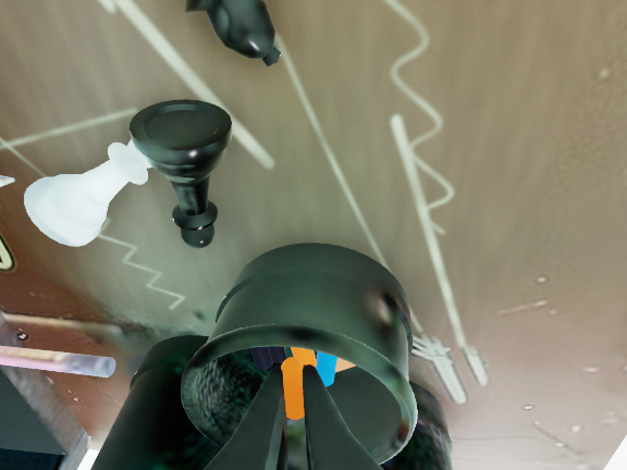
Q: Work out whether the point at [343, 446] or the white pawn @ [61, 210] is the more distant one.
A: the white pawn @ [61, 210]
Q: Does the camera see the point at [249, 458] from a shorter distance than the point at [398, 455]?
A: yes
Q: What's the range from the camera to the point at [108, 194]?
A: around 9.9cm
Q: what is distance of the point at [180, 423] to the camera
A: around 11.7cm
